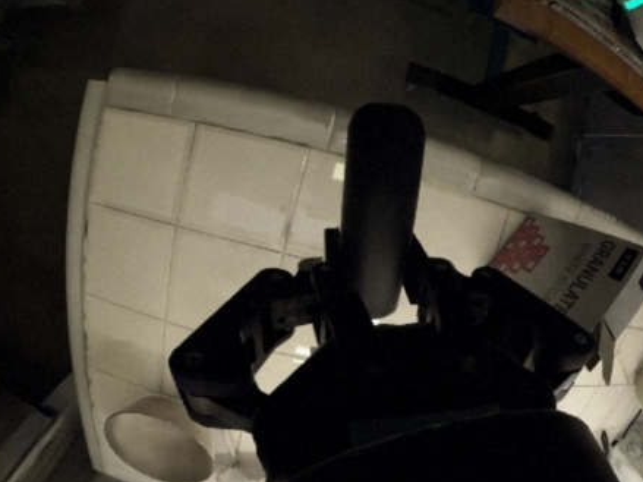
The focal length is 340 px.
Question: What's the distance to the bowl near 139,435 from the camera position? Tell me briefly.
Answer: 360 mm or so.

Question: What's the distance to pixel 444,41 from the camera position? Tell me briefly.
Answer: 1110 mm or so.

Question: What's the distance to the black handled cake server near 391,164 from the camera position? Tell me briefly.
Answer: 122 mm or so.

Question: What's the distance to pixel 591,214 from the camera position? Tell me briefly.
Answer: 328 mm or so.

Question: What's the distance to pixel 426,372 from the camera position? Tell me briefly.
Answer: 83 mm or so.

Question: What's the distance to pixel 541,145 from the camera position? Tell me briefly.
Answer: 1219 mm or so.

Question: Which is the far one, pixel 230,41 or pixel 359,311? Answer in a sentence.
Answer: Pixel 230,41 is more distant.

